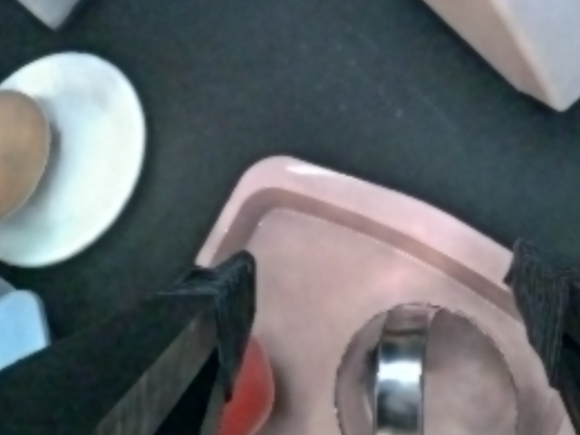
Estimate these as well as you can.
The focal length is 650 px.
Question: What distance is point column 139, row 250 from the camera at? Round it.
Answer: 29 centimeters.

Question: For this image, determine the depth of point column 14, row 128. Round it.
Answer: 28 centimeters.

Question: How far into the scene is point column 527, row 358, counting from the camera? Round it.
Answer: 22 centimeters.

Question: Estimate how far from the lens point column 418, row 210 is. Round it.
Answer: 23 centimeters.

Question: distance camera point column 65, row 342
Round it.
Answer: 10 centimeters.

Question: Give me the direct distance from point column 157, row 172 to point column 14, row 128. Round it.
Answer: 6 centimeters.

